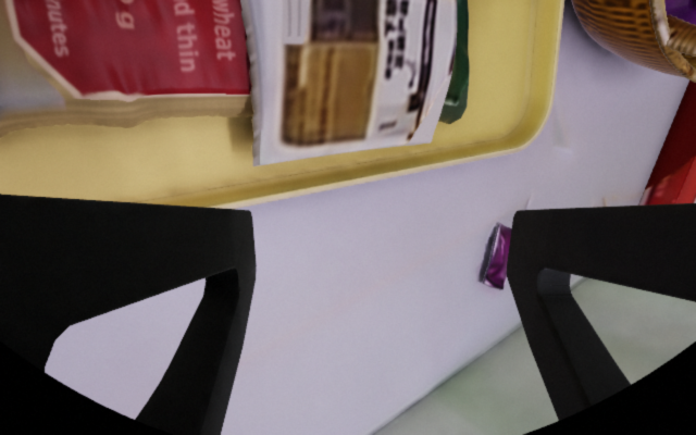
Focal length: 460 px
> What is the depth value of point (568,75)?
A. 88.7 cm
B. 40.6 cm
B. 40.6 cm
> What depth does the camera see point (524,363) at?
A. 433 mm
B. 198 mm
A. 433 mm
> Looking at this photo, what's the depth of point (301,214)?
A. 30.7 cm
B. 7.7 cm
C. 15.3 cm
A. 30.7 cm
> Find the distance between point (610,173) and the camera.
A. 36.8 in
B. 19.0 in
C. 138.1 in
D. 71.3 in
B. 19.0 in
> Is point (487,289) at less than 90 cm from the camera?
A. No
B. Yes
B. Yes
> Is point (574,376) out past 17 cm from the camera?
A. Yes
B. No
B. No
